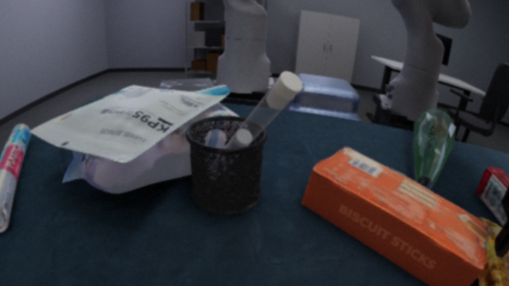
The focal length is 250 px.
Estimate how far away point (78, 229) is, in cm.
23.7
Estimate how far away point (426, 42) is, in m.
0.472
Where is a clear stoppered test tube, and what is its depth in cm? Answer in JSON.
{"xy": [249, 126], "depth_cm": 21.7}
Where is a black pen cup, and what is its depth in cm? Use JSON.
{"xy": [240, 194], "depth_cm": 27.3}
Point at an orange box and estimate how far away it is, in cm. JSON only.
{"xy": [359, 207], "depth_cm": 23.9}
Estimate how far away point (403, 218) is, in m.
0.205
